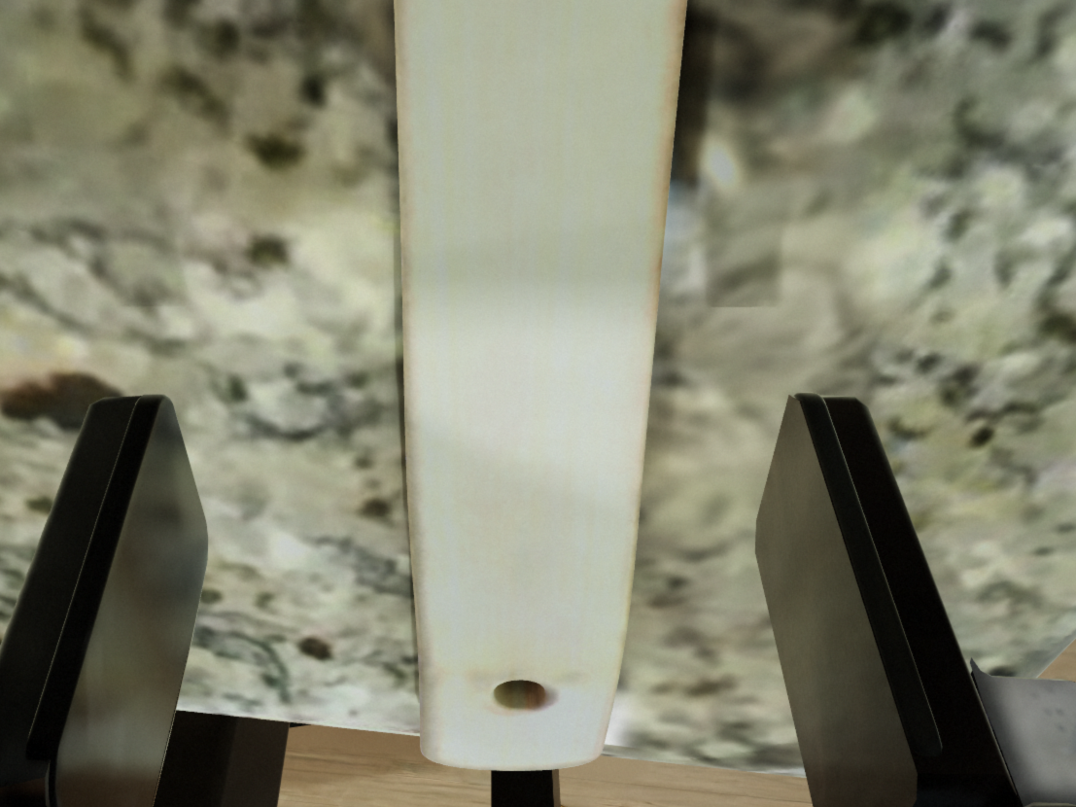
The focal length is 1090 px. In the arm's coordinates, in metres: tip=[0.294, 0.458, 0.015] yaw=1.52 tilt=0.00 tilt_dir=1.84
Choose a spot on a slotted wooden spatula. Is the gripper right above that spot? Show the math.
Slotted wooden spatula: at (533, 461)
Going straight down, the gripper lands at: (481, 379)
Error right in the picture: about 0.006 m
Error up in the picture: about -0.012 m
Picture right, in the arm's axes = (cos(yaw), sin(yaw)) = (cos(1.52), sin(1.52)) = (0.051, 0.999)
Picture up, in the arm's axes = (-sin(yaw), cos(yaw)) = (-0.999, 0.051)
Move = error right * picture right + error up * picture up = 0.006 * (0.051, 0.999) + (-0.012) * (-0.999, 0.051) = (0.012, 0.005) m
Goal = tip + move = (0.294, 0.458) + (0.012, 0.005) = (0.306, 0.463) m
Distance to move = sqrt(0.012^2 + 0.005^2) = 0.013 m
Lined up (within 0.02 m)? 0.013 < 0.02, so yes
